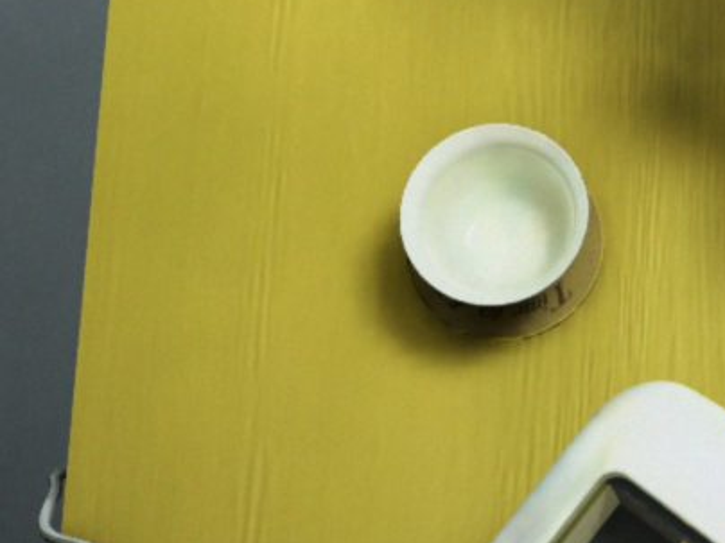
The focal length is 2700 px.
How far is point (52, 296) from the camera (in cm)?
212.4
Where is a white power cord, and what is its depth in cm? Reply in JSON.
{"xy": [47, 506], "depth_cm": 132.3}
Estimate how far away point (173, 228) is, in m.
1.345
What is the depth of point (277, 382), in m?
1.316
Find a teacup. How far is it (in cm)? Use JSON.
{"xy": [474, 235], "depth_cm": 131.7}
